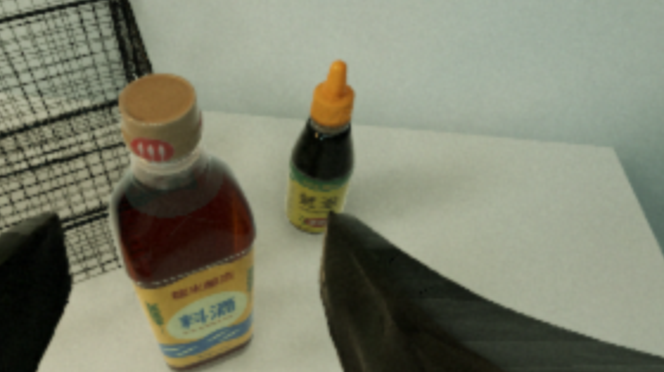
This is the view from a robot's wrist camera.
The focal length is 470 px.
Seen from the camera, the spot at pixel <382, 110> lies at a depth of 0.548 meters.
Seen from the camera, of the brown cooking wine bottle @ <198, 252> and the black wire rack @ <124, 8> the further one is the black wire rack.
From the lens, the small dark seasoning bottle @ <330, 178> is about 0.391 meters away.
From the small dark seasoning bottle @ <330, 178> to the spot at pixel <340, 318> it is 0.294 meters.
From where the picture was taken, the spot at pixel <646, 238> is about 0.515 meters away.
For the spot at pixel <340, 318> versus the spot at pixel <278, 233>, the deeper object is the spot at pixel <278, 233>.
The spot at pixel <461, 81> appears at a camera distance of 0.520 meters.
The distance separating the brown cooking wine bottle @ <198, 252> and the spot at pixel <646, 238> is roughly 0.452 meters.
